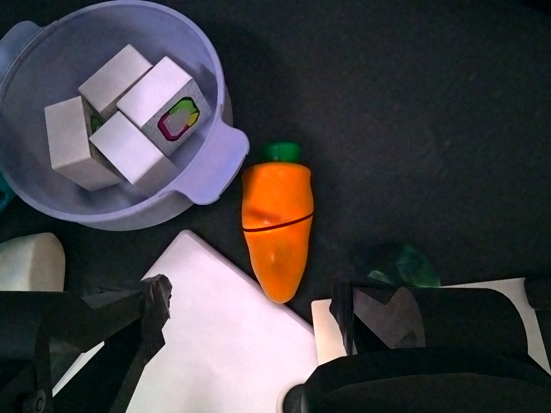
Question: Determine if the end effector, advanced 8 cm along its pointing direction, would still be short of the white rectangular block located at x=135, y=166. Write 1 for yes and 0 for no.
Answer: 0

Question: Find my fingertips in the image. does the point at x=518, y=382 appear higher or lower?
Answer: lower

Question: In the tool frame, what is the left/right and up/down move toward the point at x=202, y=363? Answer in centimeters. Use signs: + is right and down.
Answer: (-2.9, 5.6)

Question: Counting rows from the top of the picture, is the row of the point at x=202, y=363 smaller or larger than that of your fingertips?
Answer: larger

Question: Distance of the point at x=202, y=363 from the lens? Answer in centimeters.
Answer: 22.8

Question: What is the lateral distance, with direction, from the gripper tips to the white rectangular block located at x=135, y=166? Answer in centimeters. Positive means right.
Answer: -6.0

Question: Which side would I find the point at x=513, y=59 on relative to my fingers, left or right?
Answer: right

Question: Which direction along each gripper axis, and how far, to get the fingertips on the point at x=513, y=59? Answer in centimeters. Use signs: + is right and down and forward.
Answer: (14.3, -10.1, 10.8)

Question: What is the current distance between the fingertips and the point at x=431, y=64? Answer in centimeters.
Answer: 18.0

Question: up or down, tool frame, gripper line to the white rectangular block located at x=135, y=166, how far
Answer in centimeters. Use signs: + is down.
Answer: -4.2

